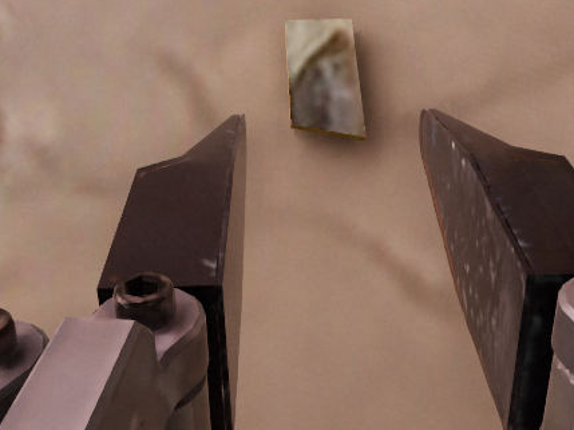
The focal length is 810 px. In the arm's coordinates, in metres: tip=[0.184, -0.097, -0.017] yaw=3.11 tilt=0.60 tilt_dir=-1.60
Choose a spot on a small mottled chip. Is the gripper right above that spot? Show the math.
Small mottled chip: at (332, 64)
Going straight down, the gripper lands at: (325, 151)
Gap right in the image ≈ 0.002 m
Gap up in the image ≈ 0.016 m
Image right, in the arm's axes = (cos(yaw), sin(yaw)) = (cos(3.11), sin(3.11)) = (-1.000, 0.032)
Image up, in the arm's axes = (-sin(yaw), cos(yaw)) = (-0.032, -1.000)
Move = gap right · image right + gap up · image up = 0.002 · (-1.000, 0.032) + 0.016 · (-0.032, -1.000) = (-0.003, -0.016) m
New position = tip + move = (0.184, -0.097) + (-0.003, -0.016) = (0.181, -0.113) m
Length of the move = √((-0.003)² + (-0.016)²) = 0.016 m
Lined up (within 0.02 m)? 0.016 < 0.02, so yes
